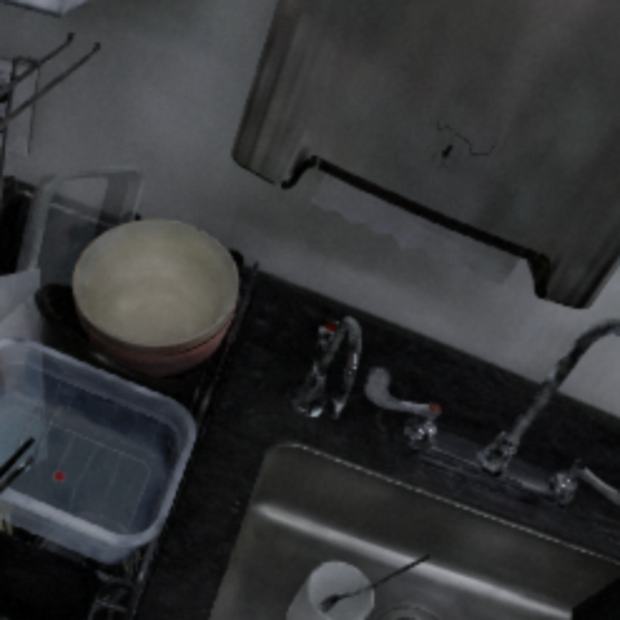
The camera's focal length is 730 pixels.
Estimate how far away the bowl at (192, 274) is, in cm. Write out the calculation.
Real size ~ 15.2 cm
Opposite edges: (73, 286), (238, 286)
Size in pixels = 238 - 73 = 165 px
Depth = focal length * real size / size in pixels = 730 * 15.2 / 165 = 67.2 cm
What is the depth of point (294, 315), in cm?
87.7
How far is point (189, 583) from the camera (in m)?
0.664
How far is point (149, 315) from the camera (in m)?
0.707
